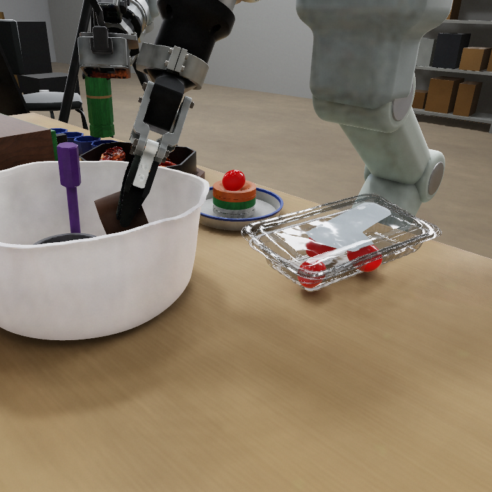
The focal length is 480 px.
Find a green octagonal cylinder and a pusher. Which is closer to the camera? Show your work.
Green octagonal cylinder: pixel (97, 88), depth ≈ 78.4 cm
Pusher: pixel (73, 179), depth ≈ 46.3 cm
Comparison: 46.3 < 78.4
Answer: pusher
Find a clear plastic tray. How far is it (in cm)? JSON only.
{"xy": [304, 237], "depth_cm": 47.0}
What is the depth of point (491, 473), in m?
0.283
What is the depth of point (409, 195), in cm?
137.7
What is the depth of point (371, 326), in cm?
41.3
